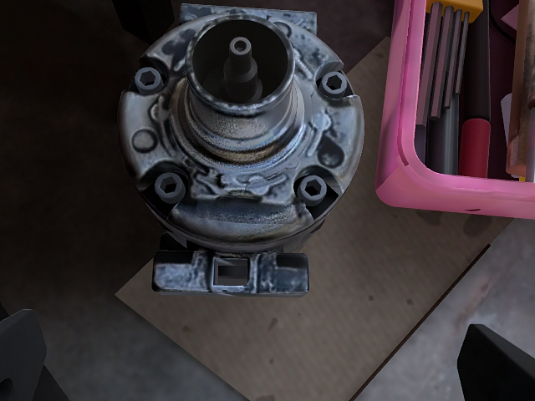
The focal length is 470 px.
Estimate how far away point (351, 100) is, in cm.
22.1
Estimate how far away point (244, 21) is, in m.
0.180
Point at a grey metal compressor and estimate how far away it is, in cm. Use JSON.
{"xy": [252, 110], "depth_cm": 17.0}
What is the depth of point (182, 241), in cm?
26.3
